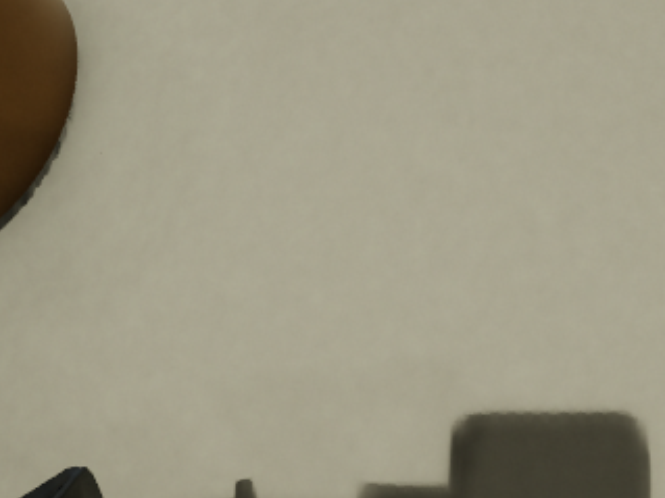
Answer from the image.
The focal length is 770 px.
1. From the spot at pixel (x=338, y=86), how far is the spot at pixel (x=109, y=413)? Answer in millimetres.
approx. 96 millimetres
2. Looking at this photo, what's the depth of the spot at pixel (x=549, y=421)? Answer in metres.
approx. 0.159 metres
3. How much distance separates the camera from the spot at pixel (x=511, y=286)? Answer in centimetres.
approx. 16.7 centimetres
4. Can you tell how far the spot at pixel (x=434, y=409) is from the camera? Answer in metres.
approx. 0.164 metres
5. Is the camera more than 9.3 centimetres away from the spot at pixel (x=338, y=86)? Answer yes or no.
yes
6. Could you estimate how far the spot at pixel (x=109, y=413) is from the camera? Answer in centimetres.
approx. 17.5 centimetres
